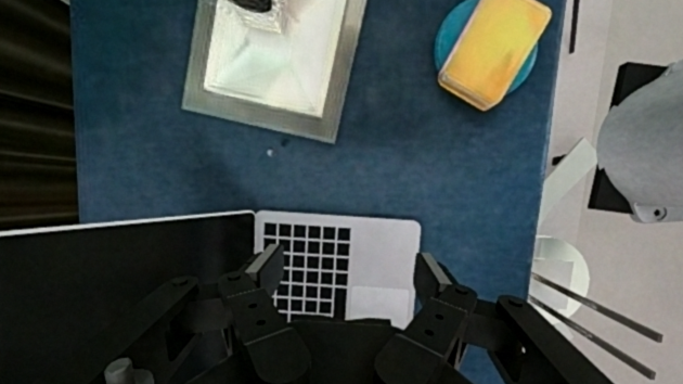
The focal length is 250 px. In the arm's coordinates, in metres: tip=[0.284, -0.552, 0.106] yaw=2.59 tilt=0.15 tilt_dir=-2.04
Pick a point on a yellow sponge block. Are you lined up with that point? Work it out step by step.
Yellow sponge block: pixel (500, 45)
Spot straight below the gripper: (353, 223)
Gap right in the picture ~ 0.142 m
Gap up in the picture ~ 0.200 m
Picture right, in the arm's axes = (cos(yaw), sin(yaw)) = (cos(2.59), sin(2.59)) = (-0.852, 0.524)
Picture up, in the arm's axes = (-sin(yaw), cos(yaw)) = (-0.524, -0.852)
Move = gap right * picture right + gap up * picture up = 0.142 * (-0.852, 0.524) + 0.200 * (-0.524, -0.852) = (-0.226, -0.096) m
Goal = tip + move = (0.284, -0.552) + (-0.226, -0.096) = (0.058, -0.648) m
Distance to move = sqrt((-0.226)**2 + (-0.096)**2) = 0.246 m
Lined up (within 0.02 m)? 0.246 >= 0.02, so no
